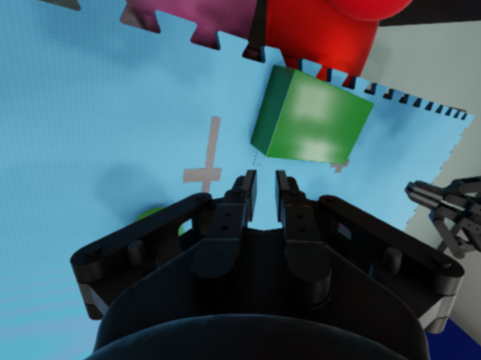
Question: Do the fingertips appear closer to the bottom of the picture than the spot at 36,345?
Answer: no

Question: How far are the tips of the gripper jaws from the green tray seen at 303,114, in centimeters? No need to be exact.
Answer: 13

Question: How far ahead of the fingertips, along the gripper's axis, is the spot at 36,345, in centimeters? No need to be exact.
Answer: 3

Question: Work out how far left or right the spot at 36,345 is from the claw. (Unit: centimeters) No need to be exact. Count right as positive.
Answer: -30

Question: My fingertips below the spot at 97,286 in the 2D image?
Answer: no

